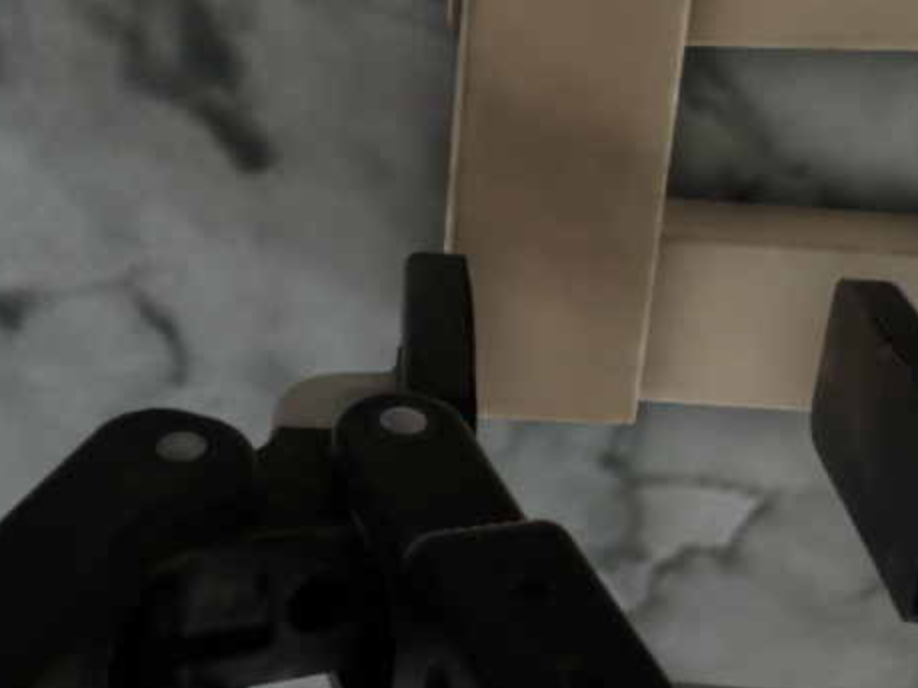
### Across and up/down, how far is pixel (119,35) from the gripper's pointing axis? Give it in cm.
left by 6.7 cm, then up by 2.8 cm

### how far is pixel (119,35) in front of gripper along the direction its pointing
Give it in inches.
1.4 in

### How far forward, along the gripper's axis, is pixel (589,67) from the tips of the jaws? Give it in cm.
0.5 cm

